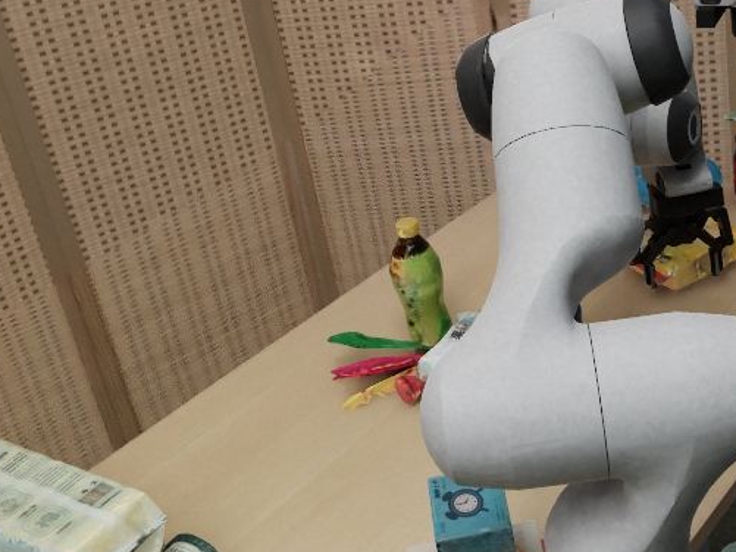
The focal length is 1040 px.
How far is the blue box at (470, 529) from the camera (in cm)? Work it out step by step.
Real size ≈ 6.8 cm
Endpoints: (435, 537), (510, 522)
Apparent size = √((510 - 435)² + (537 - 522)²) = 76 px
Depth = focal length · real size / apparent size = 1040 · 6.8 / 76 = 93.1 cm
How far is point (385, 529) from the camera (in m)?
1.13
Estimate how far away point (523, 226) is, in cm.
76.7
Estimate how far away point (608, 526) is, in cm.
76.3
